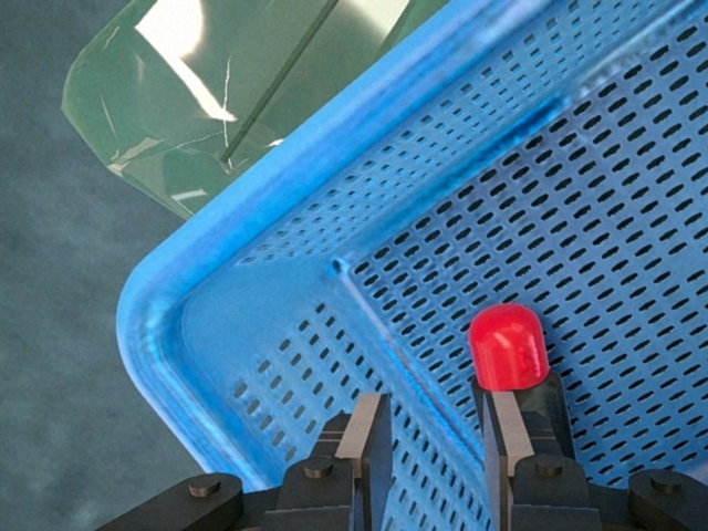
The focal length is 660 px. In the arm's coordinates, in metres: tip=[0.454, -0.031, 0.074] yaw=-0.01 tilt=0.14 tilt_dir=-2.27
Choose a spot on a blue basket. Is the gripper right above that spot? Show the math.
Blue basket: at (196, 300)
Where the gripper would land: (470, 267)
Offset right in the image ≈ -0.087 m
Offset up in the image ≈ 0.012 m (measured parallel to the ground, though from here the point appears below the landing spot)
Image right, in the arm's axes = (cos(yaw), sin(yaw)) = (cos(-0.01), sin(-0.01)) = (1.000, -0.010)
Image up, in the arm's axes = (-sin(yaw), cos(yaw)) = (0.010, 1.000)
Move = offset right × image right + offset up × image up = -0.087 × (1.000, -0.010) + 0.012 × (0.010, 1.000) = (-0.087, 0.013) m
Goal = tip + move = (0.454, -0.031) + (-0.087, 0.013) = (0.367, -0.018) m
Length of the move = √((-0.087)² + 0.013²) = 0.088 m
Lined up (within 0.02 m)? 0.088 ≥ 0.02, so no
